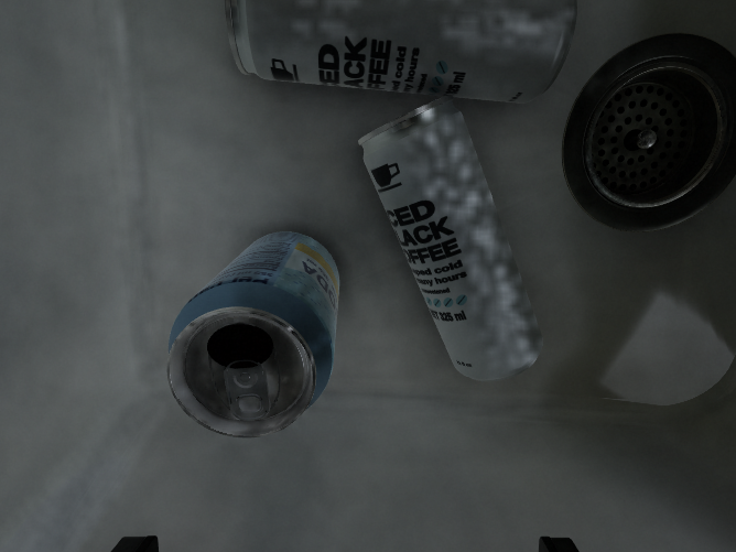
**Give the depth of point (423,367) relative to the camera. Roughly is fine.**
11 inches

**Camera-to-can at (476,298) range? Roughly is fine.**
8 inches

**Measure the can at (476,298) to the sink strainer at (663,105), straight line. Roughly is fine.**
8 inches

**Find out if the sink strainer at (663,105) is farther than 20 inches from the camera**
no

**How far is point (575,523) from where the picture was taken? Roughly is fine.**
8 inches

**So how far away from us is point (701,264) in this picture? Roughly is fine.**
10 inches

